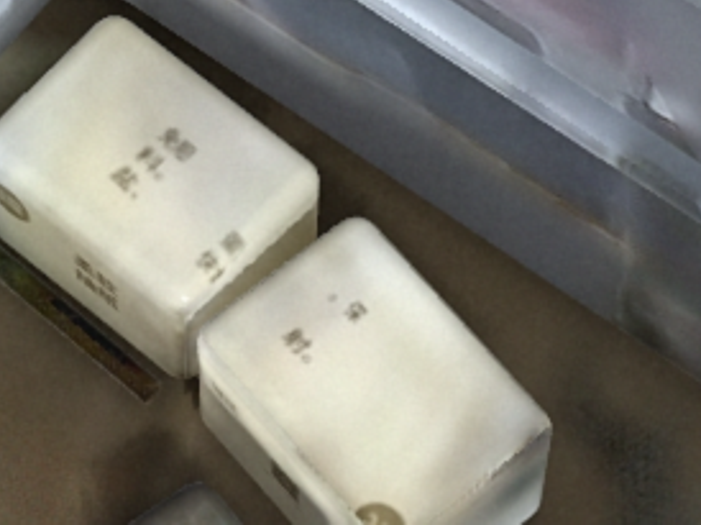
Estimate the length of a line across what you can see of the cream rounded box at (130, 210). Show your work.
Physical size ≈ 11.6 cm
Edges: (66, 290), (224, 95)
Apparent size = √((224 − 66)² + (290 − 95)²) = 251 px
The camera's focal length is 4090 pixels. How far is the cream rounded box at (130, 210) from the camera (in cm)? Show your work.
Distance from the camera = focal length × physical size / apparent size = 4090 × 11.6 / 251 = 189.0 cm
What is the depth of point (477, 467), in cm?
170.7
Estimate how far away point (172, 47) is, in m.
1.91
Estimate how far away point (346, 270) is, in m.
1.75
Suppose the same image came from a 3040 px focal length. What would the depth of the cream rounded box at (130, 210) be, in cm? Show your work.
Distance from the camera = focal length × physical size / apparent size = 3040 × 11.6 / 251 = 140.5 cm
